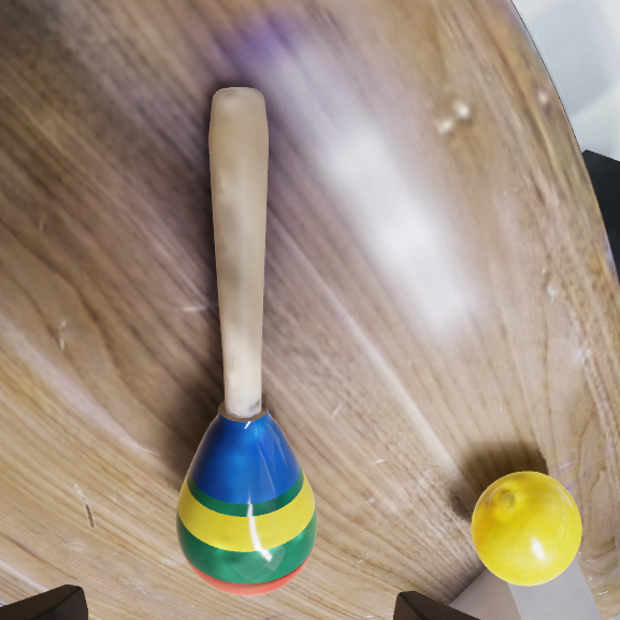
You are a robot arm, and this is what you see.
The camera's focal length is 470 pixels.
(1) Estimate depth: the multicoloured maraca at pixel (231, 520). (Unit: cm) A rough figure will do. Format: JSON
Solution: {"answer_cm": 15}
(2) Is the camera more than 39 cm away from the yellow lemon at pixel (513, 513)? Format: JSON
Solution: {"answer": false}
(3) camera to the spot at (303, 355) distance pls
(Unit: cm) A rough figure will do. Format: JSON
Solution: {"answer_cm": 18}
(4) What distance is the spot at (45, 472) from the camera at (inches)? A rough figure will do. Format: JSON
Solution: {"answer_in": 8}
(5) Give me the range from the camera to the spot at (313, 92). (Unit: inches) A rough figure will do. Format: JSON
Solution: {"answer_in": 5}
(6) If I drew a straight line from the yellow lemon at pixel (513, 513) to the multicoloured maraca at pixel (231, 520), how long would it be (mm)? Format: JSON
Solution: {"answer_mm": 128}
